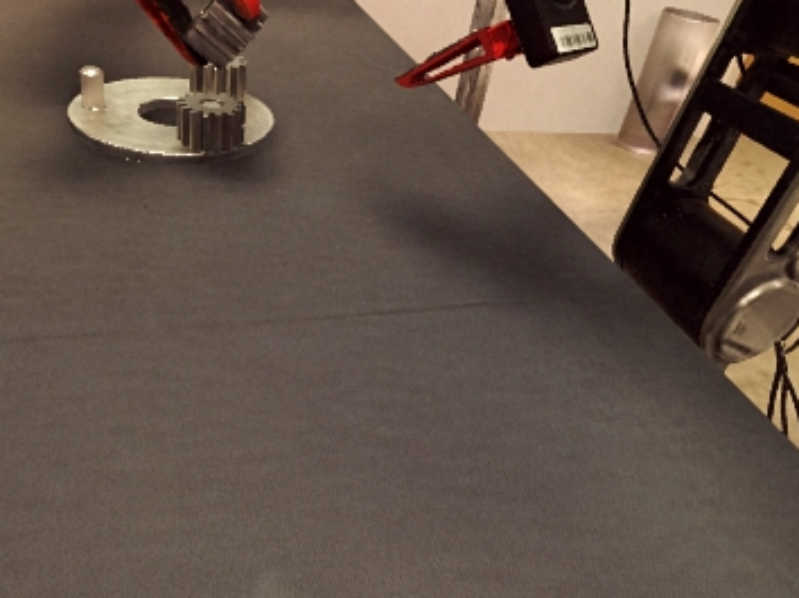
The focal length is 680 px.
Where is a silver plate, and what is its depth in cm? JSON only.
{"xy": [95, 109], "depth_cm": 46.0}
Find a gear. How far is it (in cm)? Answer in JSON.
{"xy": [197, 120], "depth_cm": 42.0}
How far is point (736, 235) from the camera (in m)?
0.720
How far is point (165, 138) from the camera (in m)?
0.439
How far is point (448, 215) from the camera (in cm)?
42.6
